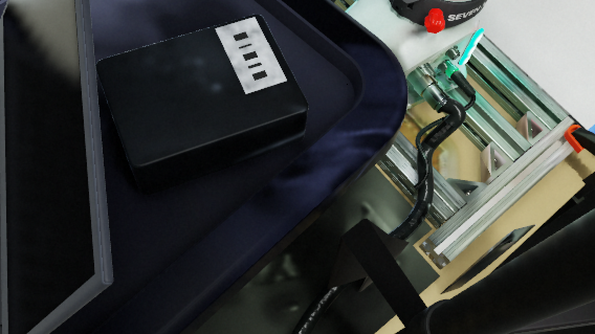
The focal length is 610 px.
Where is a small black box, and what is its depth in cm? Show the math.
Pixel: (169, 121)
Endpoints: (117, 130), (291, 69)
Span in the image = sqrt((291 - 117)^2 + (130 - 69)^2) = 184 px
Real span: about 15.4 cm
Distance from the camera = focal length * real span / span in the image = 610 * 15.4 / 184 = 51.1 cm
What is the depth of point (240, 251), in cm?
48.2
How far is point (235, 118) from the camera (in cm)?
50.0
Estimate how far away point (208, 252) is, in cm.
48.0
